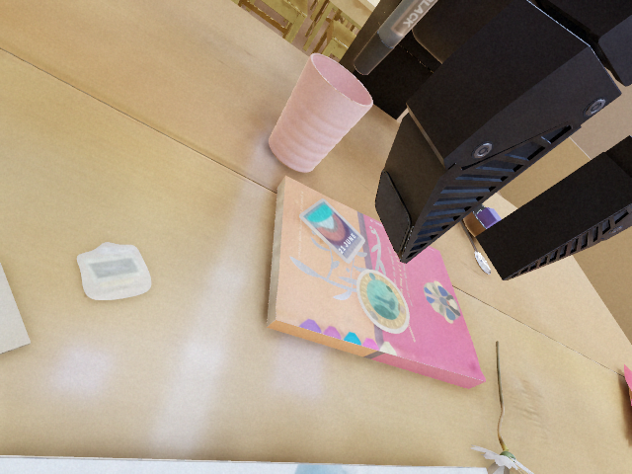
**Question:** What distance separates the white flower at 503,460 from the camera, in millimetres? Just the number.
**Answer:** 266

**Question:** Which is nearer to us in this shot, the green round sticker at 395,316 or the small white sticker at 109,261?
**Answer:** small white sticker

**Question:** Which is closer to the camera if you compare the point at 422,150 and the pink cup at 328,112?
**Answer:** point at 422,150

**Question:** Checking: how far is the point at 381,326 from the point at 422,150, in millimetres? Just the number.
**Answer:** 218

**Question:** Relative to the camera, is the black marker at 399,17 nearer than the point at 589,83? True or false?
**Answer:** False

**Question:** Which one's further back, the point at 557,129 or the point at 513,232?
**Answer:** point at 513,232

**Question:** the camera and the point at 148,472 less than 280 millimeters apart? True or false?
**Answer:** True

